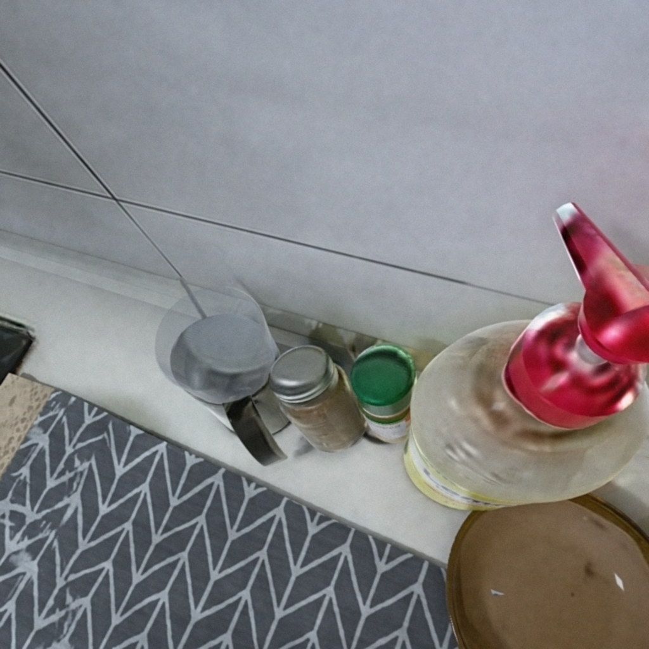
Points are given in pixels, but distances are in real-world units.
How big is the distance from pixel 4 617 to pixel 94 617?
0.244 feet

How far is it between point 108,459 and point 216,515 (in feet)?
0.362

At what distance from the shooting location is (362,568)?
1.048ft

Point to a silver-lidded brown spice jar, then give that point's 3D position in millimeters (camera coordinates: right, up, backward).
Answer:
(339, 426), at (11, -74, -322)

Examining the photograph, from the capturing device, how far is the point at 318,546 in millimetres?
329

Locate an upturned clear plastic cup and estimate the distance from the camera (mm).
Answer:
(217,362), 263 mm

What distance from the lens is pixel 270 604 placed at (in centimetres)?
32.1

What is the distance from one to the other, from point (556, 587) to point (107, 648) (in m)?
0.322

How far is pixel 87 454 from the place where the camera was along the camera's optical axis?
0.383 metres

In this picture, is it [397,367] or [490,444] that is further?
[397,367]

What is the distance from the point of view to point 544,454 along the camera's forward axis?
0.516 ft

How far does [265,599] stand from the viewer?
12.70 inches

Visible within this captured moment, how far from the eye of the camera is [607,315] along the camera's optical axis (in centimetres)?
10.6

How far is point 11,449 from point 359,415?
315 mm

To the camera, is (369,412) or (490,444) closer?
(490,444)

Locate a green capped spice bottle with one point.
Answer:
(403, 423)

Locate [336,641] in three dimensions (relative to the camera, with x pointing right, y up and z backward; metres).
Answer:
(0.008, -0.220, -0.307)

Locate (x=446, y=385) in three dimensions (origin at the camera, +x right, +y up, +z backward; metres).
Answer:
(0.049, -0.024, -0.176)

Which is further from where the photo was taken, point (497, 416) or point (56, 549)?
point (56, 549)

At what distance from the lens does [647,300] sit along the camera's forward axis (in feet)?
0.338
